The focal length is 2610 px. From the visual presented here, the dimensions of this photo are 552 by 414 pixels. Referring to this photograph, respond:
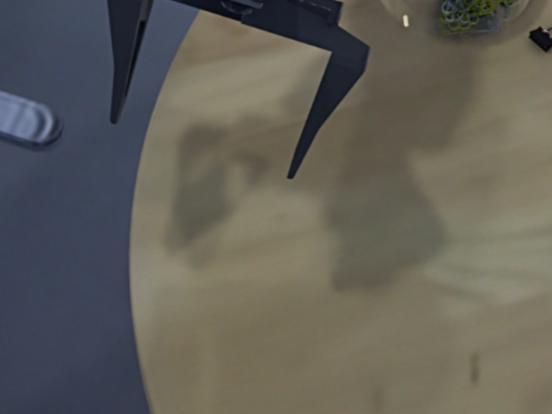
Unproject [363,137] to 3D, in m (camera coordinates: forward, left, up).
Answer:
(1.567, -0.053, 0.042)

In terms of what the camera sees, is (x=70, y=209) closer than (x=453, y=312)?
No

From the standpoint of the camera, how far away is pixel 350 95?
158.4 cm

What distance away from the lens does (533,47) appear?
62.98 inches

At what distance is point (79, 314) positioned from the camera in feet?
6.57

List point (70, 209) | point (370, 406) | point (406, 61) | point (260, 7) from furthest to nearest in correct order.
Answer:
1. point (70, 209)
2. point (406, 61)
3. point (370, 406)
4. point (260, 7)

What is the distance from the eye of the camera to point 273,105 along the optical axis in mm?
1581

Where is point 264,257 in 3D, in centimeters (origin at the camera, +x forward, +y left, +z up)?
(152.5, 0.7, -2.9)

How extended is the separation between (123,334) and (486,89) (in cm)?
50.5

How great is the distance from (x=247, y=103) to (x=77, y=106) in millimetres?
542

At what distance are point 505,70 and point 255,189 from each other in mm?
174

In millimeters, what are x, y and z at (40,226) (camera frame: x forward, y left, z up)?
(2046, 184, -15)

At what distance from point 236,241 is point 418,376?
13.8cm

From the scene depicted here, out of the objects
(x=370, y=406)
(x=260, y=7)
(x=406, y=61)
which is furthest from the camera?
(x=406, y=61)

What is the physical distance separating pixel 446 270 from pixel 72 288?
0.56 metres

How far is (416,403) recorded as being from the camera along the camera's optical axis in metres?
1.47

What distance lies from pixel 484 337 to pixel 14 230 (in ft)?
2.11

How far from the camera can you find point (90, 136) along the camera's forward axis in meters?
2.09

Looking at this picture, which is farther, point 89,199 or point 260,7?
point 89,199

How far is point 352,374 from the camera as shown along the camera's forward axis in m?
1.48

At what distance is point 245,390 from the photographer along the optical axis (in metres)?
1.48

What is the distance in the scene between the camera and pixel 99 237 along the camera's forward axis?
203.9cm
